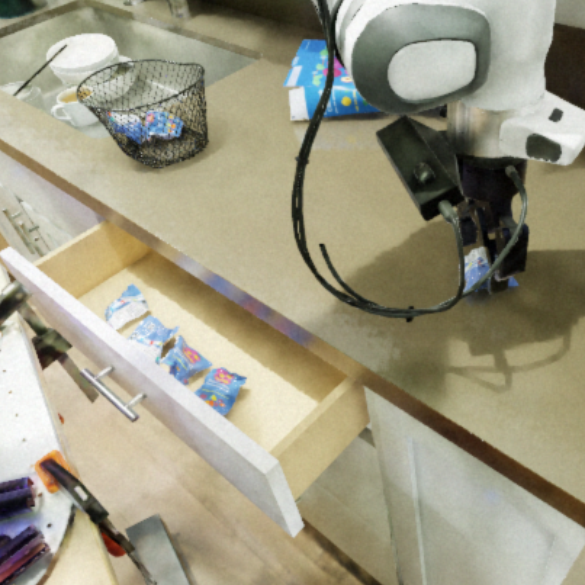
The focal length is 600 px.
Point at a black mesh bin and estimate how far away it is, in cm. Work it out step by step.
Pixel: (142, 158)
Edges: (96, 117), (205, 110)
Size in the image = √((205 - 96)² + (117 - 110)²) = 109 px
Actual size ≈ 17.4 cm
Distance from the camera = focal length × actual size / size in the image = 600 × 17.4 / 109 = 95.8 cm
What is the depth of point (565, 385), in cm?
59.1
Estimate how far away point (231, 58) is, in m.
1.306
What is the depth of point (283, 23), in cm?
131.6
